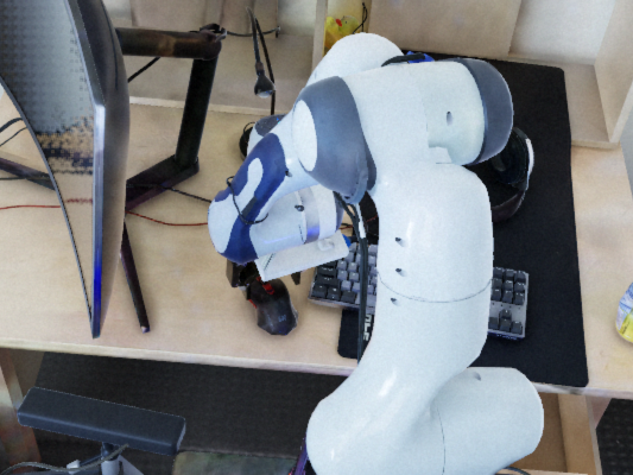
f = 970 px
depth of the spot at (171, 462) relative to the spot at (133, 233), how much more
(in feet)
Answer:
2 ft
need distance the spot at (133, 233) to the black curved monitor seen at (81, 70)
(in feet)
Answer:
2 ft
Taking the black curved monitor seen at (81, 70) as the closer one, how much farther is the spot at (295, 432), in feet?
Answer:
4 ft
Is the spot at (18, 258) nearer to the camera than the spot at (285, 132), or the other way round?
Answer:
The spot at (285, 132)
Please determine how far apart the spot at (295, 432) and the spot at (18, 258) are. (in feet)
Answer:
3 ft
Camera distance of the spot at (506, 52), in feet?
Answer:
7 ft
